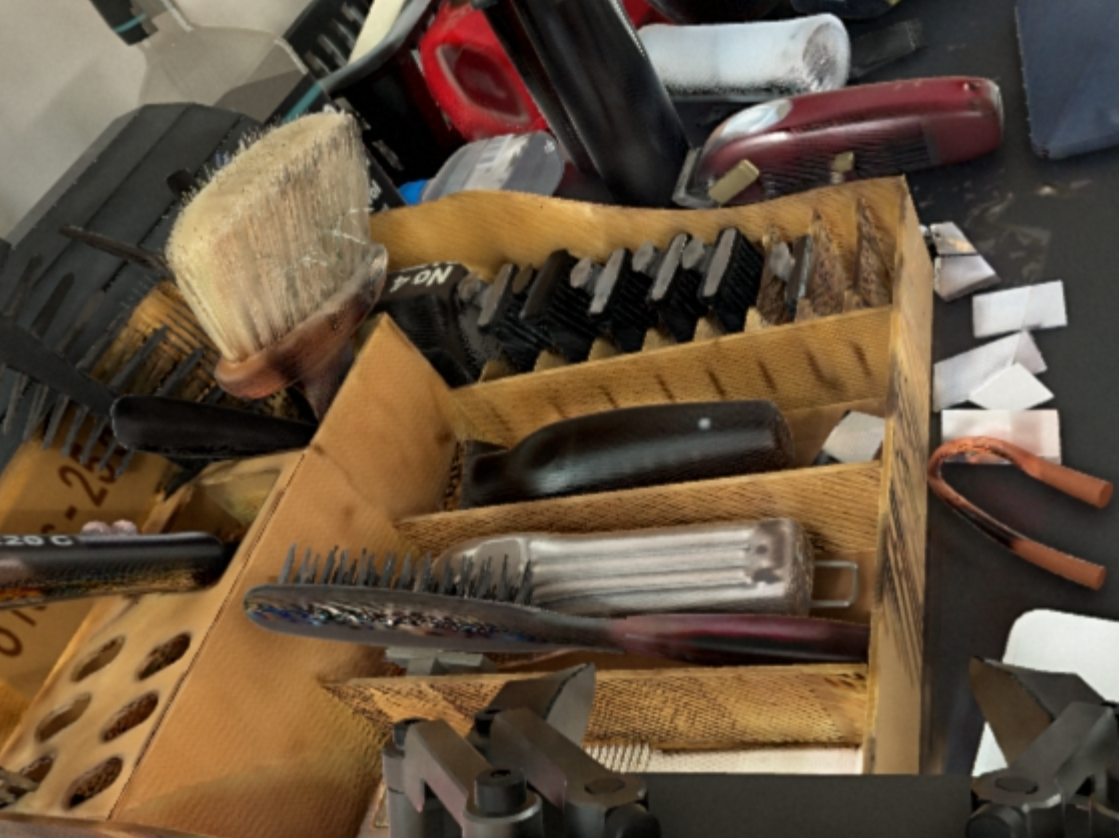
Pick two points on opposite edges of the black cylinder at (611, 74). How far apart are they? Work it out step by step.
Real size ≈ 5.6 cm
Edge pixels: (560, 100), (648, 56)
Size in pixels = sqrt((648 - 560)^2 + (100 - 56)^2) = 98 px
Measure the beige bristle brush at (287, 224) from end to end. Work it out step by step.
Real size ≈ 12.1 cm
Edge pixels: (224, 389), (330, 112)
Size in pixels = sqrt((330 - 224)^2 + (389 - 112)^2) = 297 px
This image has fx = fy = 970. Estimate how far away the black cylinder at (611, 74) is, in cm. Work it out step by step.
Depth = focal length * real size / size in pixels = 970 * 5.6 / 98 = 55.4 cm
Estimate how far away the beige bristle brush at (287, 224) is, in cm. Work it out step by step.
Depth = focal length * real size / size in pixels = 970 * 12.1 / 297 = 39.5 cm
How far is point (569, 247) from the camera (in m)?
0.502
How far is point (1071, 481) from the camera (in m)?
0.353
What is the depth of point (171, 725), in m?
0.328
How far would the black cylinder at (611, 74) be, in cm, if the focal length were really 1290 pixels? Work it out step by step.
Depth = focal length * real size / size in pixels = 1290 * 5.6 / 98 = 73.7 cm
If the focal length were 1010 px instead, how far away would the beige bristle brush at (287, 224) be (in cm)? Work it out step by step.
Depth = focal length * real size / size in pixels = 1010 * 12.1 / 297 = 41.1 cm
